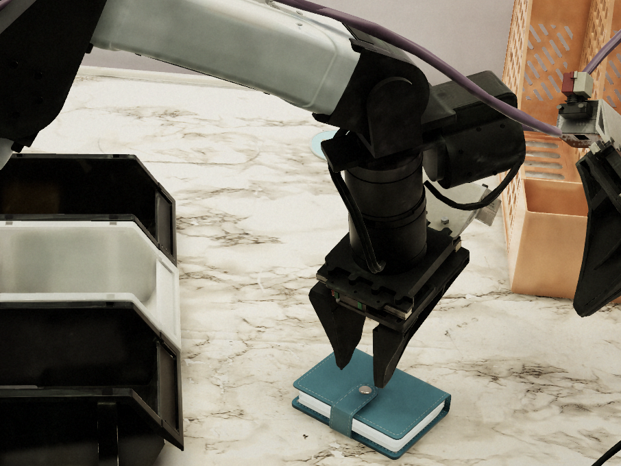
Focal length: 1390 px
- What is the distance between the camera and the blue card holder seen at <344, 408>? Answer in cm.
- 109.8 centimeters
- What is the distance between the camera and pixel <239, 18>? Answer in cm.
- 86.8 centimeters
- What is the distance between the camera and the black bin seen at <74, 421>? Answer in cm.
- 102.8 centimeters
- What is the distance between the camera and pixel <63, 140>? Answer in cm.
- 149.5 centimeters
